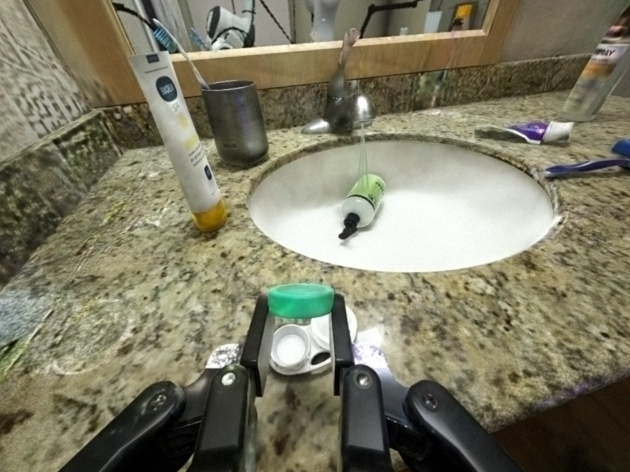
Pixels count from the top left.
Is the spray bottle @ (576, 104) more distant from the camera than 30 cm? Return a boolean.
True

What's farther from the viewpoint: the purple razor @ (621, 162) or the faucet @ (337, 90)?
The faucet

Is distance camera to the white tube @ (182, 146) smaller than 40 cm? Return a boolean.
True

